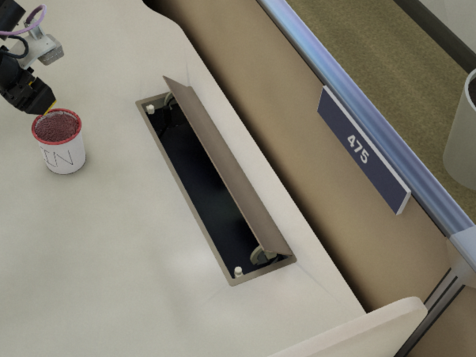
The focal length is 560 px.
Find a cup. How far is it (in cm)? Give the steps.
Location: (51, 134)
Edges: (41, 150), (81, 132)
Size in pixels = √((81 - 41)² + (150 - 132)²) = 44 px
Physical size ≈ 8.4 cm
Distance = focal length · physical size / size in pixels = 560 · 8.4 / 44 = 106.9 cm
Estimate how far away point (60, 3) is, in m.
1.428
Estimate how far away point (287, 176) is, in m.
1.139
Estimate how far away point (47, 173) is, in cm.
111.3
